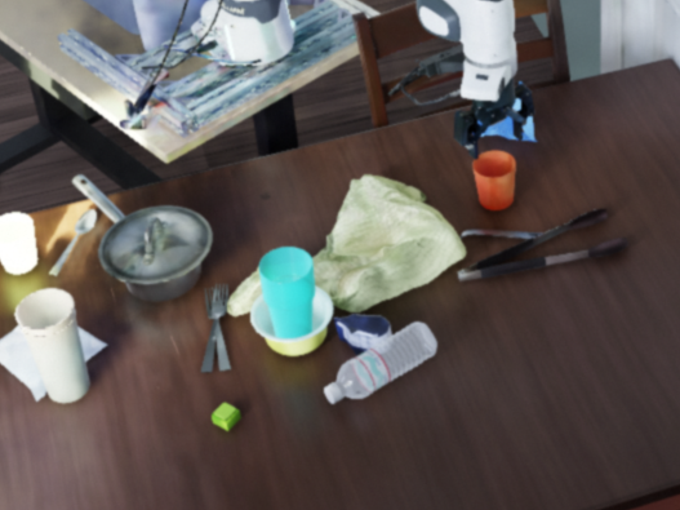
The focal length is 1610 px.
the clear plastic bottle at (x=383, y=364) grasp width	6 cm.
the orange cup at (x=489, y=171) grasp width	7 cm.
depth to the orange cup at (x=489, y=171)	292 cm.
